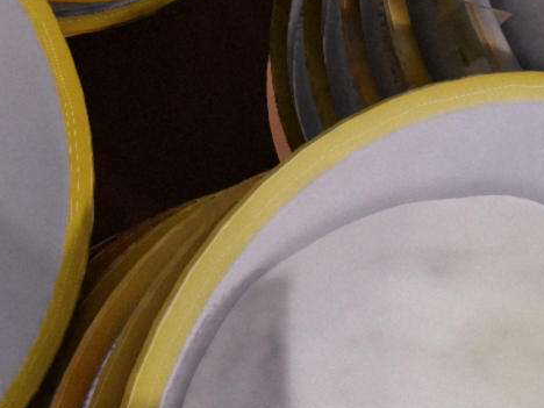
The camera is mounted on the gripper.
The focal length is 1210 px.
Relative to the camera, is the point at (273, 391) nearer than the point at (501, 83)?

No.

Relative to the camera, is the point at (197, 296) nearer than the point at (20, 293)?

Yes.

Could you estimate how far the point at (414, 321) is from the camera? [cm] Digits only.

18.9

